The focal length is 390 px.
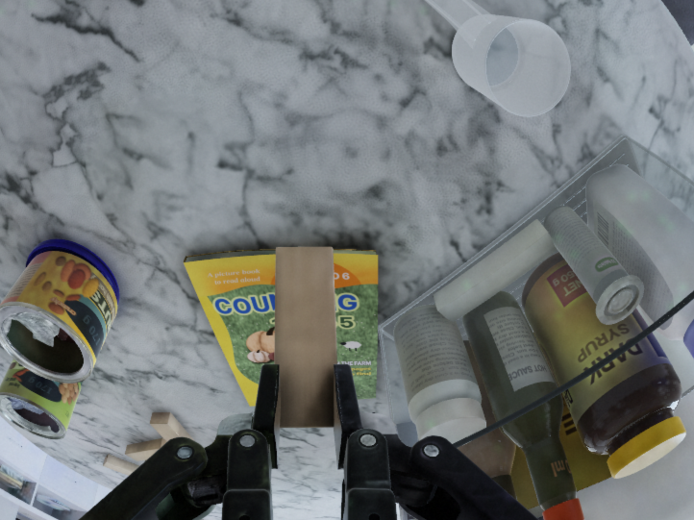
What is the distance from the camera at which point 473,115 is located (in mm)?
210

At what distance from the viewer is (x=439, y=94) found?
201mm

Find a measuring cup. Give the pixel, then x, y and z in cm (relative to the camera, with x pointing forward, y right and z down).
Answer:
(502, 63), at (19.0, 9.0, -11.2)

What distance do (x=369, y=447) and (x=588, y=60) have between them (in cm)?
24.6

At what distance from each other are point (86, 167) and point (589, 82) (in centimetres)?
32.2

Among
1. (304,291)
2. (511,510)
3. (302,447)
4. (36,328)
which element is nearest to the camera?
(511,510)

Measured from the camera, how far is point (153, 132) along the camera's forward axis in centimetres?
19.6

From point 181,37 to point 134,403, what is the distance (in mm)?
371

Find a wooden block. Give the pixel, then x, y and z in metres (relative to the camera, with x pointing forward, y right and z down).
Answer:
(311, 339), at (0.150, -0.014, 0.031)

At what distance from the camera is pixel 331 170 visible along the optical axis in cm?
22.5

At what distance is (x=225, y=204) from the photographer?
0.757ft

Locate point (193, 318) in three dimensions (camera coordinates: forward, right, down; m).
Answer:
(0.288, -0.122, 0.046)

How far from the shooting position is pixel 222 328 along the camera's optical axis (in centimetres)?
28.6

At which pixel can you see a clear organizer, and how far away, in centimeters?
[568,274], 20.1 centimeters

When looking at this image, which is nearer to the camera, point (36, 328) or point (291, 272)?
point (291, 272)

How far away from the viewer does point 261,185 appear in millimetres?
226

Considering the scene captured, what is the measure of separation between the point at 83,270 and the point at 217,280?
99 millimetres

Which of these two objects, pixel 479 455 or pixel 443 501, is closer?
pixel 443 501

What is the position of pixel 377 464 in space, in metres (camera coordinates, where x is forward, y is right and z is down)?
(0.096, 0.010, 0.056)

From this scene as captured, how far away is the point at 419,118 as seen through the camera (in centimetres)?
20.9
